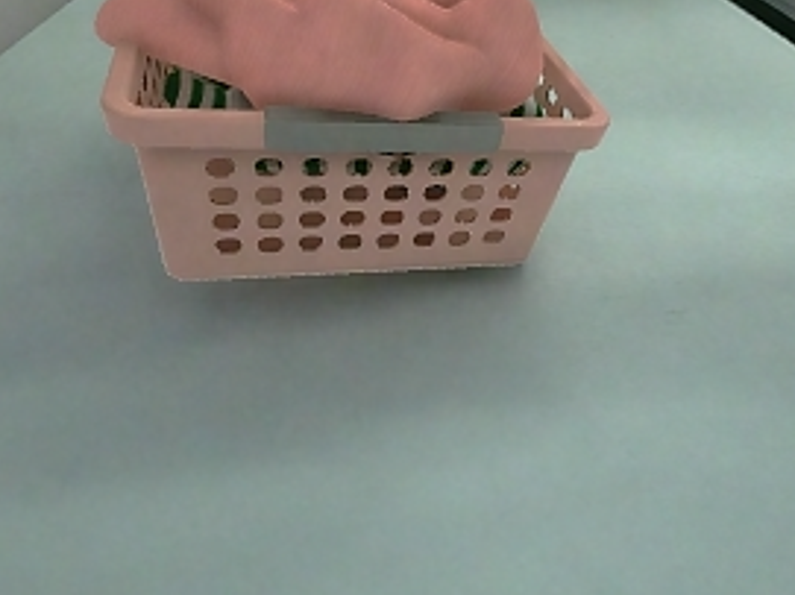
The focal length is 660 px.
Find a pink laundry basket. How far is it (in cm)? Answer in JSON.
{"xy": [265, 230], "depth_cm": 27.2}
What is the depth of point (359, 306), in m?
0.307
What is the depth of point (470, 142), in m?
0.257
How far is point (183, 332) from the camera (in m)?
0.293
